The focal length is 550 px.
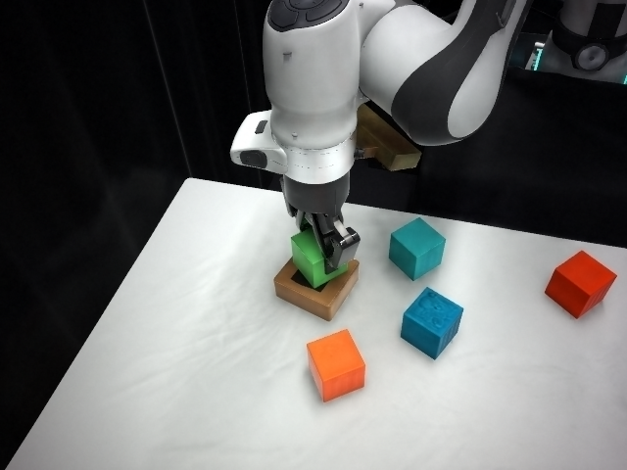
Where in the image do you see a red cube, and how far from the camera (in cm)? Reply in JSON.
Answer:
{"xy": [574, 295], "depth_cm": 70.0}

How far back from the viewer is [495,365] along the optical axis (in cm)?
67.9

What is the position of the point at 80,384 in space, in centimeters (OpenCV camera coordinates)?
(-29.1, 18.7, 68.5)

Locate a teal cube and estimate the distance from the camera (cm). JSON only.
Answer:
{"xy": [409, 254], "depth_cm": 74.2}

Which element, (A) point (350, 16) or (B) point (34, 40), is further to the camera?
(B) point (34, 40)

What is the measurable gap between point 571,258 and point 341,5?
0.469m

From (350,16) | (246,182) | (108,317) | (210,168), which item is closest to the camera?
(350,16)

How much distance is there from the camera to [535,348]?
694 millimetres

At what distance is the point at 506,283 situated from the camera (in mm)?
763

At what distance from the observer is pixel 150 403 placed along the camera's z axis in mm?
663

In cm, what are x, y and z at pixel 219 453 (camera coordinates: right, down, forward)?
(-10.6, 24.8, 62.0)

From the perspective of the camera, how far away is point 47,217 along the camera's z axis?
916 millimetres

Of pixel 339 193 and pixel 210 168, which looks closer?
pixel 339 193

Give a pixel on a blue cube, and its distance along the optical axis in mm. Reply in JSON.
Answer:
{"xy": [440, 317], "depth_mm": 663}

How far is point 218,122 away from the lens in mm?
1500

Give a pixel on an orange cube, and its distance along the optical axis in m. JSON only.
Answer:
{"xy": [326, 358], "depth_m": 0.633}

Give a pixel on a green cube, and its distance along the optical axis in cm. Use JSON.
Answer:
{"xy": [306, 243], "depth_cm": 70.4}

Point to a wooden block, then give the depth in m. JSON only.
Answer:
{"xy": [293, 285], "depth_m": 0.727}

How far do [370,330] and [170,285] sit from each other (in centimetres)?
29.1

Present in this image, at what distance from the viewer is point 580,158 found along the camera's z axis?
833 millimetres

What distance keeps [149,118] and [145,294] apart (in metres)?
0.491

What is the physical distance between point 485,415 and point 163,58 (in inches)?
37.47

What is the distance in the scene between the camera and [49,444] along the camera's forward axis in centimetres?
63.5
